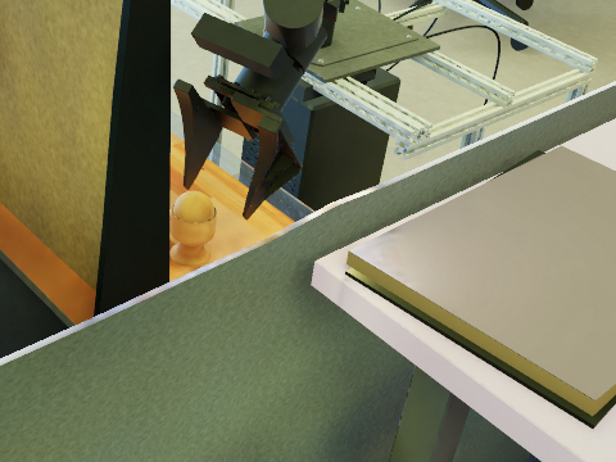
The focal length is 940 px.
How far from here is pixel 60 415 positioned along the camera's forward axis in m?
0.67

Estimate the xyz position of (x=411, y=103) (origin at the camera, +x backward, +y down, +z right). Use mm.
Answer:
(-2546, -344, 278)

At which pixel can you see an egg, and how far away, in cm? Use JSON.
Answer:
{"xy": [193, 204], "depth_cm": 93.1}

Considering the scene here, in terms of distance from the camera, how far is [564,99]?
8.837 ft

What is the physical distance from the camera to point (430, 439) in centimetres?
77.6

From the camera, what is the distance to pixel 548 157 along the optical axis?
88.8 centimetres

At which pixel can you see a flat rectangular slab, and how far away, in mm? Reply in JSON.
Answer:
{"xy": [569, 284], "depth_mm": 726}

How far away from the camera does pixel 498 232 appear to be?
0.77 meters

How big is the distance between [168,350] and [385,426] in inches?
17.86

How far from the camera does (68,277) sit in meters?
0.93

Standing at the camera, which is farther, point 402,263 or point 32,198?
point 32,198

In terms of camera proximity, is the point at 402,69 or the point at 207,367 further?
the point at 402,69

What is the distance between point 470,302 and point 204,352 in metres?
0.22

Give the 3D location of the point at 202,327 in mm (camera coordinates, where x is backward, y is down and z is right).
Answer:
(-738, 76, -83)

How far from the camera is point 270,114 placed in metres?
0.89

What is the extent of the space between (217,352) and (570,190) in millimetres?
343

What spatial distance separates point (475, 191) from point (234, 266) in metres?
0.24

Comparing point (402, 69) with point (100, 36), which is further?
point (402, 69)

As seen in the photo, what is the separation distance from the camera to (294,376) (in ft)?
3.00
